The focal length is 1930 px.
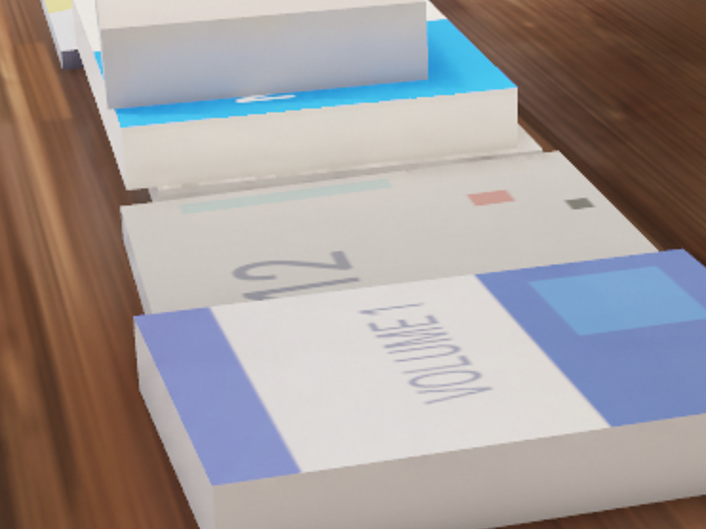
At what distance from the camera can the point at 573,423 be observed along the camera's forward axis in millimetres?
633

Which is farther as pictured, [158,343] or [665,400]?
[158,343]

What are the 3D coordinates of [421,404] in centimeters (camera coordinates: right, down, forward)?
(2.3, 4.7, 65.1)

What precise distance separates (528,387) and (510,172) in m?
0.260

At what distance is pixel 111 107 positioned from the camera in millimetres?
912

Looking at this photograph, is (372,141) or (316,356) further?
(372,141)

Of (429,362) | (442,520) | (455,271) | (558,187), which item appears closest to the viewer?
(442,520)

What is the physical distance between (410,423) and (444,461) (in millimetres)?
24

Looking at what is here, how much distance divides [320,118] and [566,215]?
13.2 cm

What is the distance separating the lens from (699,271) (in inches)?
29.50

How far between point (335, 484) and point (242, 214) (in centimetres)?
27.3

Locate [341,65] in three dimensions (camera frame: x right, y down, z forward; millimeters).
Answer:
(-5, -95, 927)

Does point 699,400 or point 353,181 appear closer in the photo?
point 699,400

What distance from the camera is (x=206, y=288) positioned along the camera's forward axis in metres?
0.788

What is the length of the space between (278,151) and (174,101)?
0.185 ft

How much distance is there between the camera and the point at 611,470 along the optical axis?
25.04 inches

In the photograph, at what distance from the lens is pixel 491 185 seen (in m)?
0.889

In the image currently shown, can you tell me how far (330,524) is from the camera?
0.618 meters

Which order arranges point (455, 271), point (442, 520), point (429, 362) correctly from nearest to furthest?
point (442, 520)
point (429, 362)
point (455, 271)

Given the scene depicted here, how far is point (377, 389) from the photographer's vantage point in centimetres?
66.3

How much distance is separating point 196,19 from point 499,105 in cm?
14.9

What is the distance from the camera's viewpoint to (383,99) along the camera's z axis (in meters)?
0.911

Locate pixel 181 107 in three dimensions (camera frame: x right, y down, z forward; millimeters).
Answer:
(-81, -74, 912)
